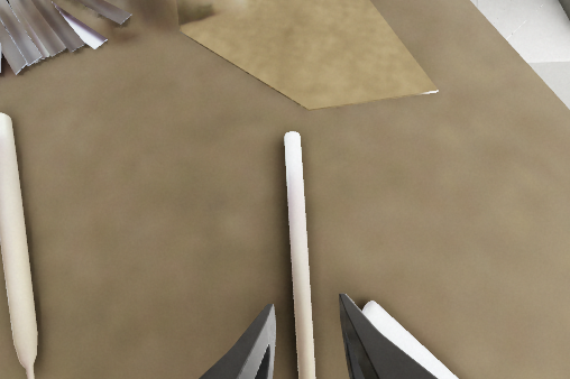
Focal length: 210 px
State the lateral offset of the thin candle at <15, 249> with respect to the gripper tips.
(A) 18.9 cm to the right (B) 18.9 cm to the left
B
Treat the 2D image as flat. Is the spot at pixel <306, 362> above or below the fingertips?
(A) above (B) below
B
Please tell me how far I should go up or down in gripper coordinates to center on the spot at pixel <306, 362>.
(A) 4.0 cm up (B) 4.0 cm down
B
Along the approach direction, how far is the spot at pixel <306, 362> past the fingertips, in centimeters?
0.6 cm
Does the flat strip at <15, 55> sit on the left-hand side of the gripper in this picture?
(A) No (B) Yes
B
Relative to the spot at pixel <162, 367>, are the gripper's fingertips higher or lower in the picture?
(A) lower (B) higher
B
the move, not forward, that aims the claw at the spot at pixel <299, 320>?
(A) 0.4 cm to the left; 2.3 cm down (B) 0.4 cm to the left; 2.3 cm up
A
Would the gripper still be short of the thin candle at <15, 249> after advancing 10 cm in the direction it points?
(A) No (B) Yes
A
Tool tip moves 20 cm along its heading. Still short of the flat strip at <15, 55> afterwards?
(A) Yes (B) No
B
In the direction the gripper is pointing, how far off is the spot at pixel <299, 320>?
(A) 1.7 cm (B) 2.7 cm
A
